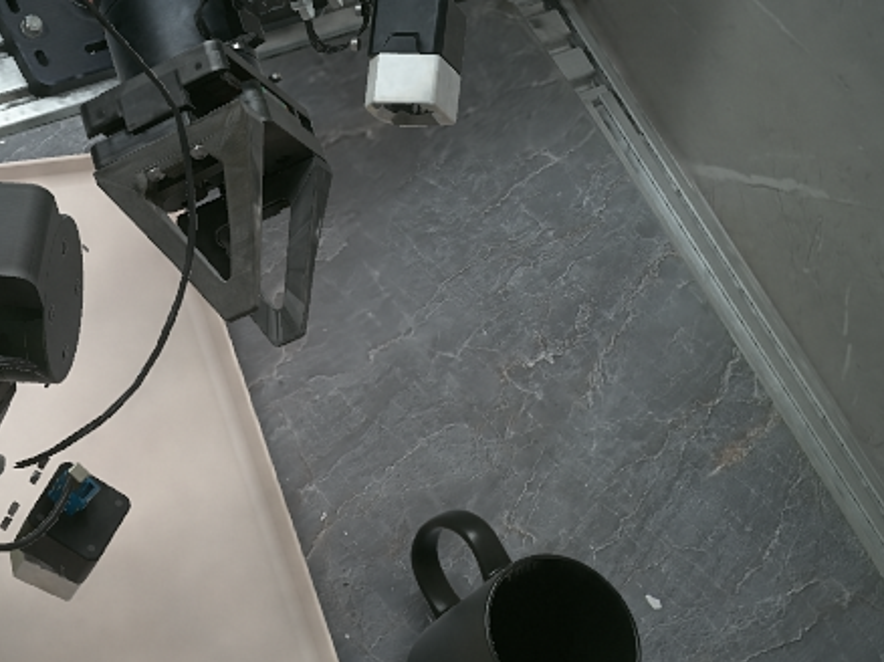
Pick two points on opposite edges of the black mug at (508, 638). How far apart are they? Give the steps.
True size ≈ 11.2 cm
Edge pixels: (420, 634), (641, 645)
Size in the image = √((641 − 420)² + (645 − 634)²) = 221 px
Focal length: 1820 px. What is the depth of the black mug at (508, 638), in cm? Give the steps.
Depth = focal length × true size ÷ size in the image = 1820 × 11.2 ÷ 221 = 92.2 cm
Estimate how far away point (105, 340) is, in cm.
94.6
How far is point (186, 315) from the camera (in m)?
0.967
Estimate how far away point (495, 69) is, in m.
1.109
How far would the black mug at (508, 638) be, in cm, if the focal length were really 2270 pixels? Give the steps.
Depth = focal length × true size ÷ size in the image = 2270 × 11.2 ÷ 221 = 115.0 cm
